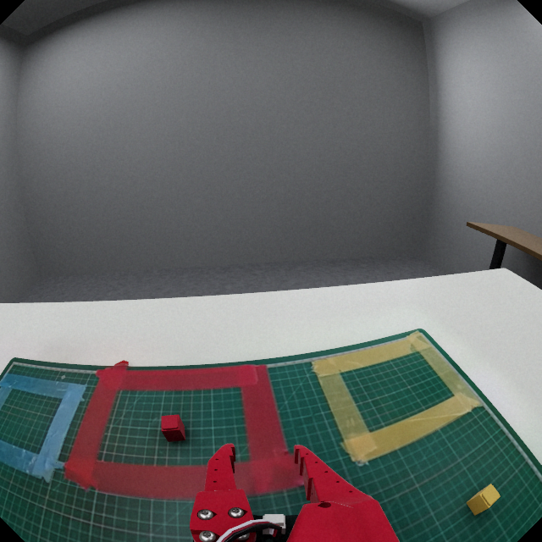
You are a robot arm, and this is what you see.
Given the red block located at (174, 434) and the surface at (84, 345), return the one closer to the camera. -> the red block located at (174, 434)
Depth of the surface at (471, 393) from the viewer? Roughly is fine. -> approximately 19 centimetres
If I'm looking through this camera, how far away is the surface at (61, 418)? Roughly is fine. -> approximately 16 centimetres
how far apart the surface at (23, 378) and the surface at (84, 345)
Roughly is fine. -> approximately 11 centimetres
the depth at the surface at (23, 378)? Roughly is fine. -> approximately 19 centimetres
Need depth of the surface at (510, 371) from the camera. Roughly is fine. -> approximately 21 centimetres
